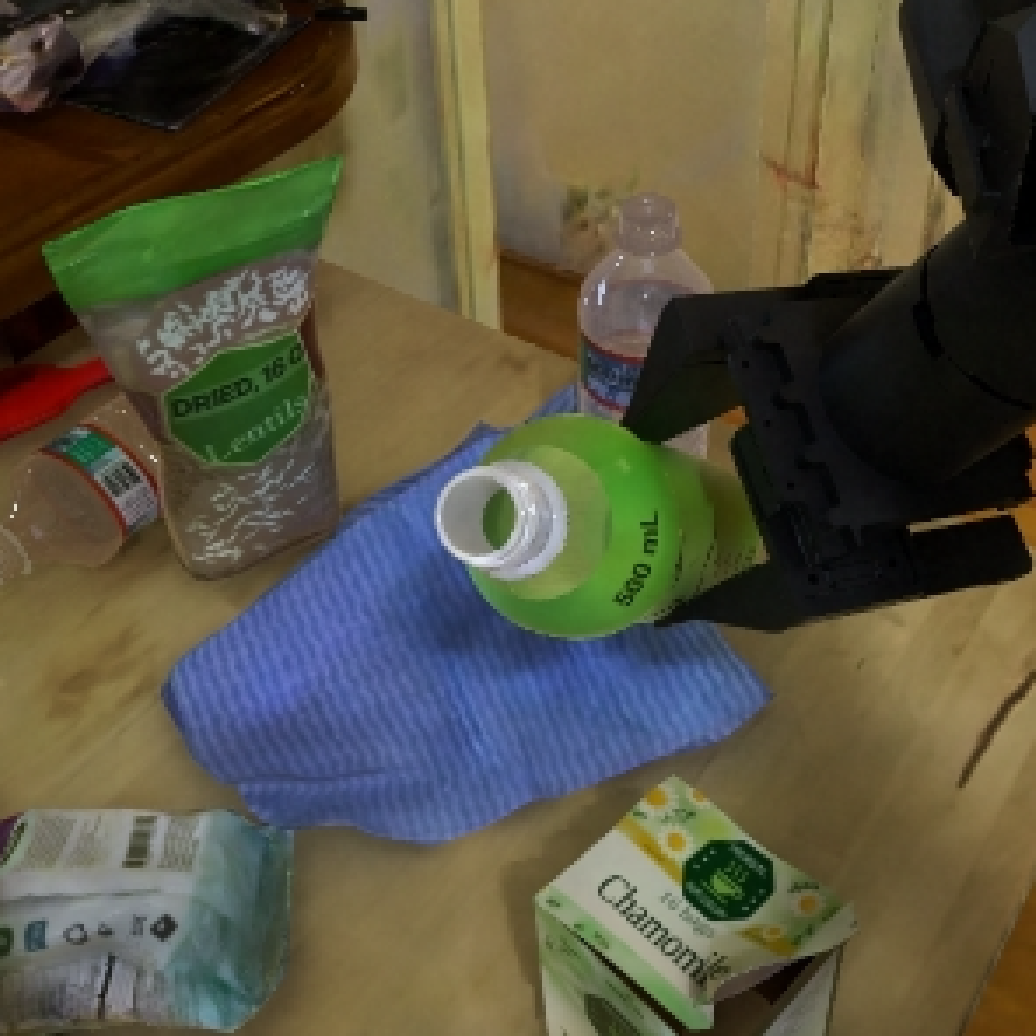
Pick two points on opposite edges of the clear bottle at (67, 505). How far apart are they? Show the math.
Actual size ≈ 6.5 cm
Opposite edges: (34, 455), (104, 561)
Size in pixels = √((104 − 34)² + (561 − 455)²) = 127 px
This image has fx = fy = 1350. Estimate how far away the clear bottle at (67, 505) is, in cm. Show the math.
Distance from the camera = focal length × actual size ÷ size in pixels = 1350 × 6.5 ÷ 127 = 69.1 cm
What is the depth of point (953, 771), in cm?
59.7
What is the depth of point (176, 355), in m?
0.603
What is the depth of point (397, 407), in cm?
80.5
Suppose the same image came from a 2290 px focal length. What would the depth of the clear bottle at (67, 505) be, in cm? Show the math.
Distance from the camera = focal length × actual size ÷ size in pixels = 2290 × 6.5 ÷ 127 = 117.2 cm
